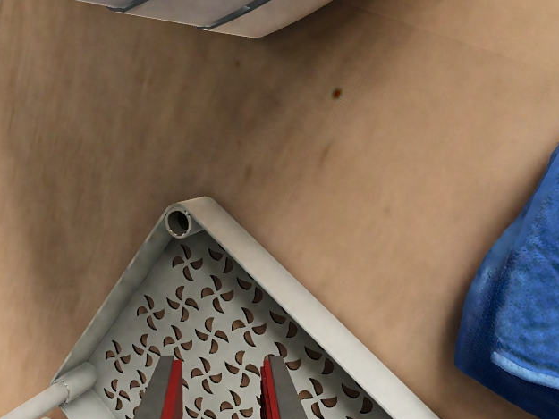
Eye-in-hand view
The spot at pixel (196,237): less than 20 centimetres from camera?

no

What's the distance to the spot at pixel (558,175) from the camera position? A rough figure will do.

around 19 centimetres

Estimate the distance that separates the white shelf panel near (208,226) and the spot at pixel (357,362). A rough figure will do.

around 9 centimetres

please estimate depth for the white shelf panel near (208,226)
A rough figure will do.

around 25 centimetres

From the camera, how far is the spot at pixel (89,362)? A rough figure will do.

around 33 centimetres

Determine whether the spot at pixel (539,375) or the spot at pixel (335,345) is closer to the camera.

the spot at pixel (539,375)

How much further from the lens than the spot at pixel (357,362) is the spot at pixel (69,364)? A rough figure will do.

around 7 centimetres

